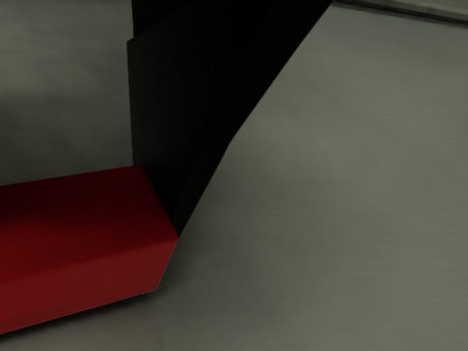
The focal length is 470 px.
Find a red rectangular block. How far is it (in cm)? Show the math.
Location: (119, 214)
Edge pixels: (51, 177), (72, 313)
Size in the image = sqrt((72 - 51)**2 + (313 - 177)**2) = 138 px
Actual size ~ 3.4 cm
Depth = focal length * actual size / size in the image = 470 * 3.4 / 138 = 11.6 cm
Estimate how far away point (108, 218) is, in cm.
11.0
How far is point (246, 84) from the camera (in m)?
0.091
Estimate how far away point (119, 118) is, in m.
0.190
